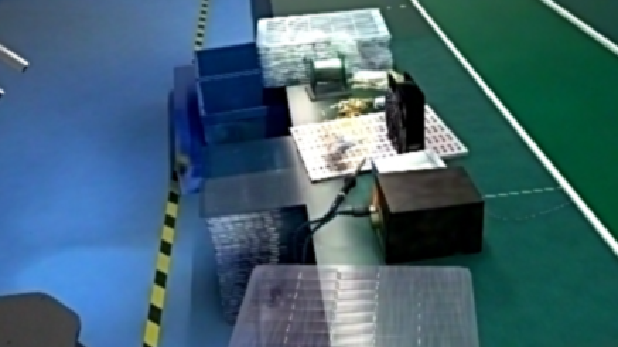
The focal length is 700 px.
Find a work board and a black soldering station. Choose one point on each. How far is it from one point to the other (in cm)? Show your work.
Work board: pixel (317, 166), depth ≈ 139.9 cm
Black soldering station: pixel (430, 220), depth ≈ 108.2 cm
Gap across the image ≈ 19.6 cm
Depth gap = 139.9 - 108.2 = 31.7 cm
Straight-line distance = √(gap across the image² + depth gap²) = √(19.6² + 31.7²) = 37.3 cm
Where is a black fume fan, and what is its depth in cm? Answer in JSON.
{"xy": [400, 109], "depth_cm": 138.4}
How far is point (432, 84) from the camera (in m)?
1.731
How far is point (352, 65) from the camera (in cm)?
176.7
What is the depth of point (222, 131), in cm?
284.3
